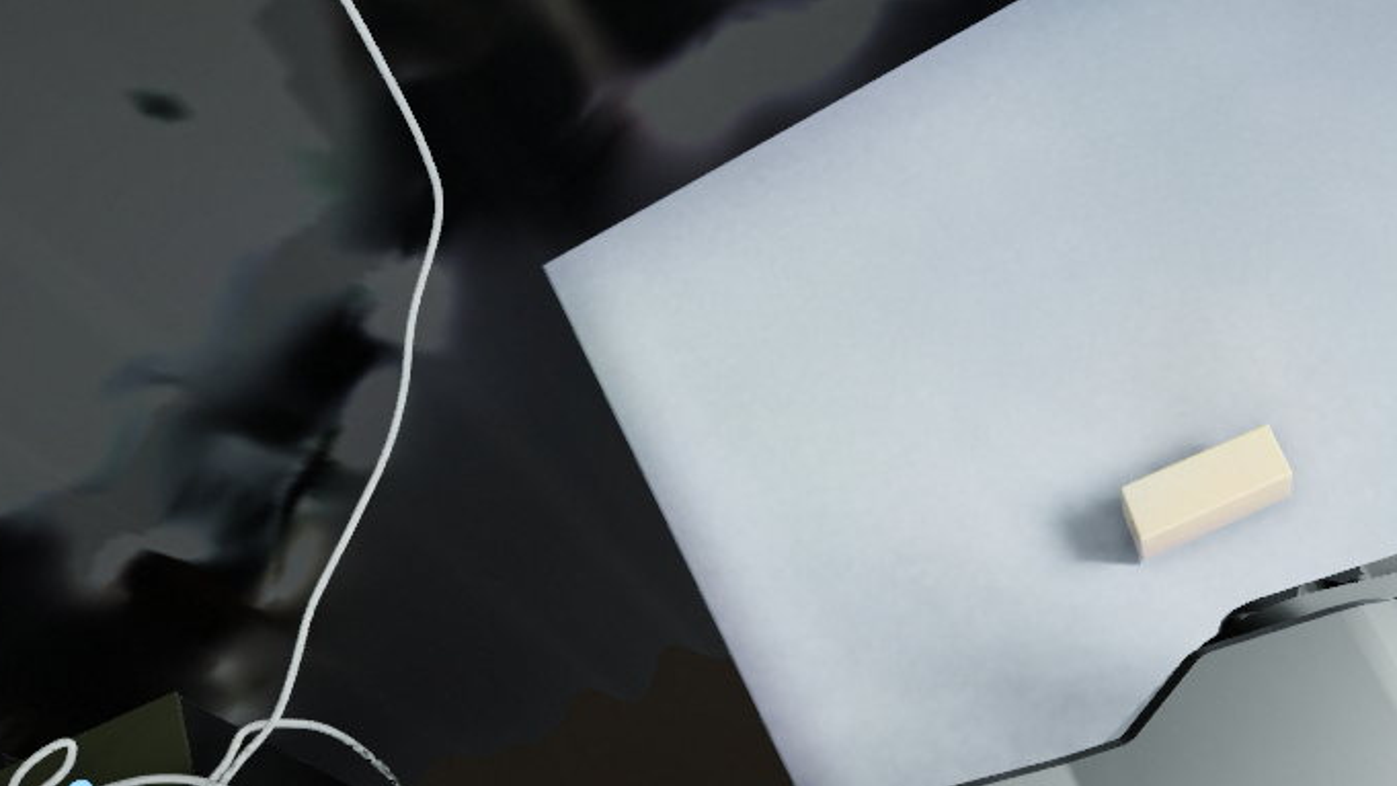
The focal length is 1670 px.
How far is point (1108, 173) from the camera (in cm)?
68.5
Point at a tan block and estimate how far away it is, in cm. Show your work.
Location: (1217, 481)
Edges: (1128, 525), (1285, 457)
Size in the image = sqrt((1285 - 1128)^2 + (525 - 457)^2) = 171 px
True size ≈ 6.0 cm
Depth = focal length * true size / size in the image = 1670 * 6.0 / 171 = 58.6 cm
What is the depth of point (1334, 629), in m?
0.304
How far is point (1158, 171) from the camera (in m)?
0.680
